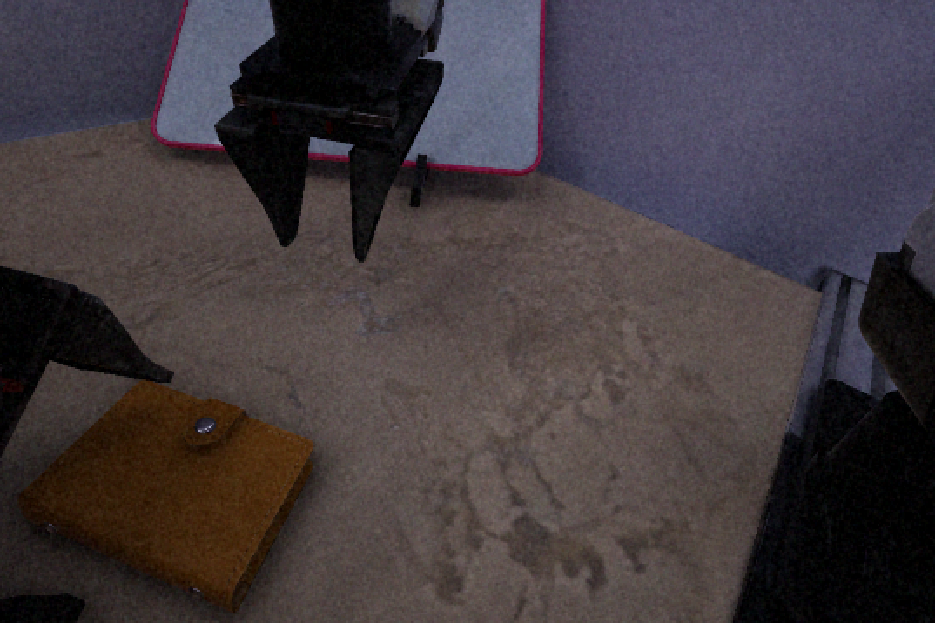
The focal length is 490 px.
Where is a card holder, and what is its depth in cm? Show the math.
Pixel: (159, 451)
Opposite edges: (78, 439), (280, 530)
Size in the image = sqrt((280 - 78)^2 + (530 - 439)^2) = 222 px
True size ≈ 10.5 cm
Depth = focal length * true size / size in the image = 490 * 10.5 / 222 = 23.2 cm
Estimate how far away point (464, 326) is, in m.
0.36
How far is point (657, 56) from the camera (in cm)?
54.1
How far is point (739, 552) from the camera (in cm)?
24.9
